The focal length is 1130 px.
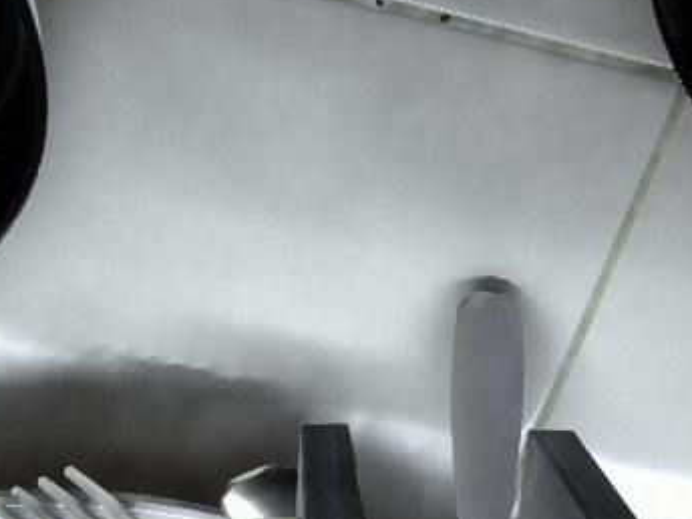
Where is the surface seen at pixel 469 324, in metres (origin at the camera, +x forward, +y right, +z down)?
(0.197, 0.021, 0.011)

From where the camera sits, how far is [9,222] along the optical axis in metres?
0.15

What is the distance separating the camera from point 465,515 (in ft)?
0.64

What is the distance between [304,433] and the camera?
162 millimetres

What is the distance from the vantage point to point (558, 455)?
0.519ft

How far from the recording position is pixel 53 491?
18.4cm

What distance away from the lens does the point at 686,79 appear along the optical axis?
135 mm

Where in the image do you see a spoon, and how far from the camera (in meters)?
[485, 443], 0.196 meters

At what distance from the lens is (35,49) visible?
0.14 metres

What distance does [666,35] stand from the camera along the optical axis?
0.13 metres

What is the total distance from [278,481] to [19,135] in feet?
0.24

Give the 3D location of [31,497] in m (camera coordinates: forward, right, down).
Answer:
(0.187, -0.053, 0.040)
